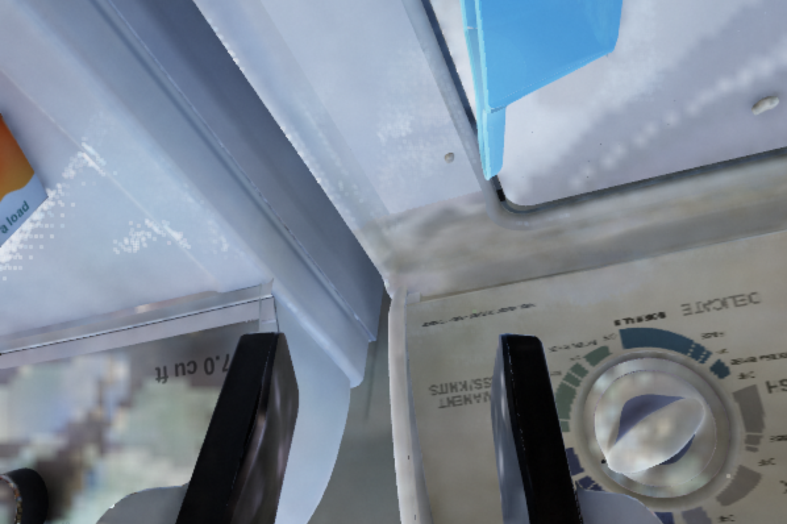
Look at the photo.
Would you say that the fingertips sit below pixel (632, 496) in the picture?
no

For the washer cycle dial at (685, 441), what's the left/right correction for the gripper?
right 114 millimetres

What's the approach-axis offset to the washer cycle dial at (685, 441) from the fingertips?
around 57 millimetres

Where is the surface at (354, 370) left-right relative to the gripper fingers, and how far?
left 48 millimetres

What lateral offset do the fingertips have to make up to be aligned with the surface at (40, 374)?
left 275 millimetres

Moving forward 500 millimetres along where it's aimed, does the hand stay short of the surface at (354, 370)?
no

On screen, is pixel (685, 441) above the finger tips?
no

